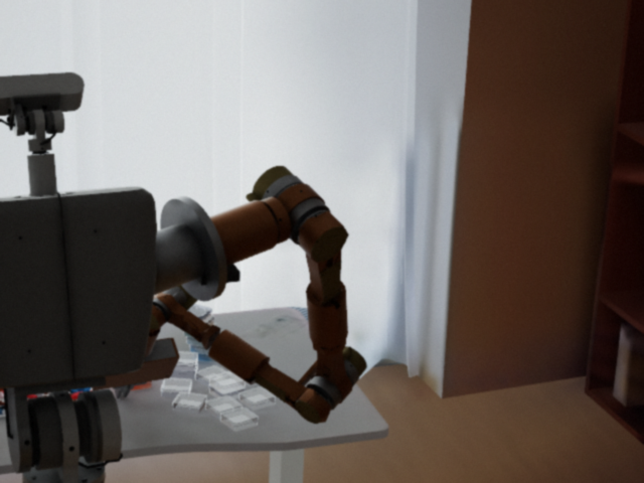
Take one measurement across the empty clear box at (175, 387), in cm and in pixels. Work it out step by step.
Actual size ≈ 5.8 cm
Edge pixels: (161, 387), (190, 387)
Apparent size = 190 - 161 = 29 px
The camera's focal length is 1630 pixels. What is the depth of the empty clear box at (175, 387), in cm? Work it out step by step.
Distance = focal length * actual size / apparent size = 1630 * 5.8 / 29 = 326.0 cm
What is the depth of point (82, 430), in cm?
241.0
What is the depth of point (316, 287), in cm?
265.6
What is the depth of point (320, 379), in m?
2.85
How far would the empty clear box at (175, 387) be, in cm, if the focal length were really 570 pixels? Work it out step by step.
Distance = focal length * actual size / apparent size = 570 * 5.8 / 29 = 114.0 cm
